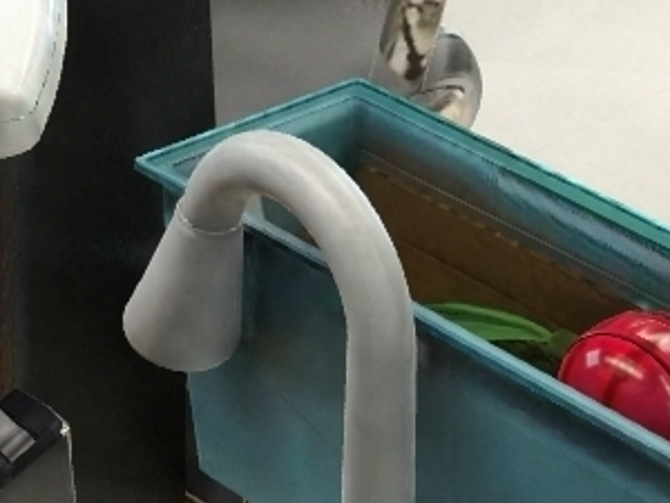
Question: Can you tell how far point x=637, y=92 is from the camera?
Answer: 267.7 cm.

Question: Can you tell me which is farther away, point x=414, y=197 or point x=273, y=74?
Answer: Point x=273, y=74.

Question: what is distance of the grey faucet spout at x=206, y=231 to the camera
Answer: 85.5 cm.

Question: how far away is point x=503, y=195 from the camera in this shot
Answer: 92.1 cm.

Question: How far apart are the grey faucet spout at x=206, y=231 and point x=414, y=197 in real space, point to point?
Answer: 11.4 cm.

